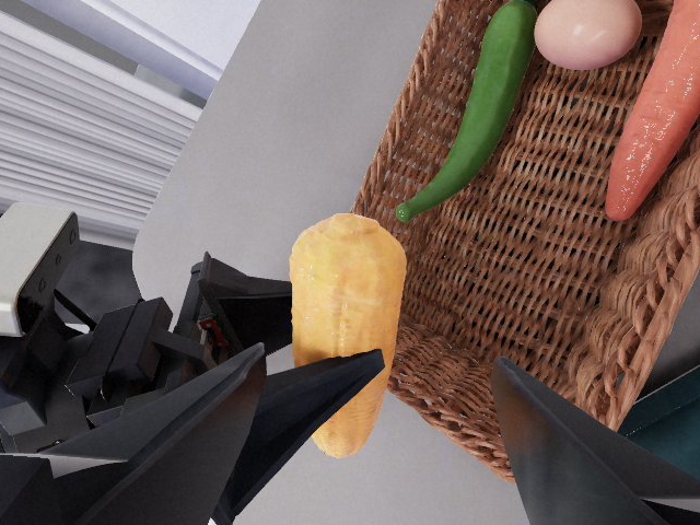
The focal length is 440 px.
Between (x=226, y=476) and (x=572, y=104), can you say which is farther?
(x=572, y=104)

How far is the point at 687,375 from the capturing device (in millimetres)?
208

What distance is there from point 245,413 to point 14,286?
9.1 cm

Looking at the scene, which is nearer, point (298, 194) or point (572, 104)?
point (572, 104)

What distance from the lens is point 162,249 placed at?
0.64 m

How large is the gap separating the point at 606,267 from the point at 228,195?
435 millimetres

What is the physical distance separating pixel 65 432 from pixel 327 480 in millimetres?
239

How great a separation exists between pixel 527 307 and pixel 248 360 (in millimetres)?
196

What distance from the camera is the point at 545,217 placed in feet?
0.87

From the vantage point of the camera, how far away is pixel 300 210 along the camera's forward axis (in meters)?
0.45

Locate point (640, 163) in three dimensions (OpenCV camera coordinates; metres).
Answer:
(0.144, -0.049, 0.212)

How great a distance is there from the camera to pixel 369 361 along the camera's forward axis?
175mm

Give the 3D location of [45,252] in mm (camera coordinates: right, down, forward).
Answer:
(-107, -4, 156)

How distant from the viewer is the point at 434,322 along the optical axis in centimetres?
30.3

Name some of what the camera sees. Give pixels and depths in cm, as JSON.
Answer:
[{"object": "corn", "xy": [364, 273], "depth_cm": 15.6}, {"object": "green vegetable", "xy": [503, 70], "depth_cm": 27.3}]

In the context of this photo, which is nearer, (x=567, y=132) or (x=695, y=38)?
(x=695, y=38)

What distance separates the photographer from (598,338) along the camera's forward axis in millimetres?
211

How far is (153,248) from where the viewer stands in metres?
0.66
